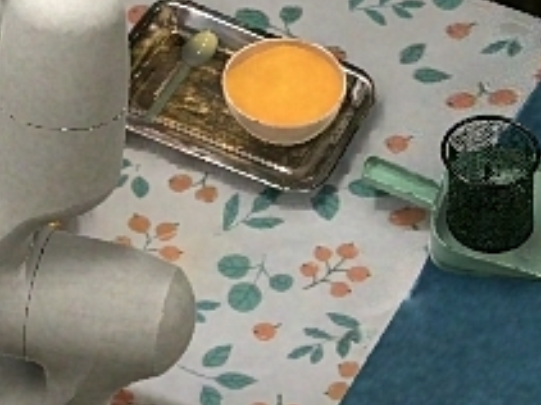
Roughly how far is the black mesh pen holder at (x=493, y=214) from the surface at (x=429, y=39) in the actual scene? As the crow flies, the black mesh pen holder at (x=493, y=214) to the surface at (x=429, y=39) is 0.29 meters.
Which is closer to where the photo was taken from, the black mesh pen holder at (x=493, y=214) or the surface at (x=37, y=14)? Comparing the black mesh pen holder at (x=493, y=214) with the surface at (x=37, y=14), the nearer to the camera is the surface at (x=37, y=14).
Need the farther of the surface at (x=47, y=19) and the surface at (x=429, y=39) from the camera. As for the surface at (x=47, y=19) and the surface at (x=429, y=39), the farther away is the surface at (x=429, y=39).
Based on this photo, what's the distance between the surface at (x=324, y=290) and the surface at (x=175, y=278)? Straight-line distance, the surface at (x=324, y=290) to the surface at (x=175, y=278): 0.53 meters.
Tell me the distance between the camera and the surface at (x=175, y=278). The surface at (x=175, y=278) lies at roughly 3.75 meters from the camera.
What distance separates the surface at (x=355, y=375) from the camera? By my estimate, the surface at (x=355, y=375) is 4.20 meters from the camera.
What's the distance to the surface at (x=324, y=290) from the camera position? From the lens, the surface at (x=324, y=290) is about 4.27 meters away.
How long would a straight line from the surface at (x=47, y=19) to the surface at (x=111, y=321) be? The straight-line distance between the surface at (x=47, y=19) and the surface at (x=111, y=321) is 0.27 meters.
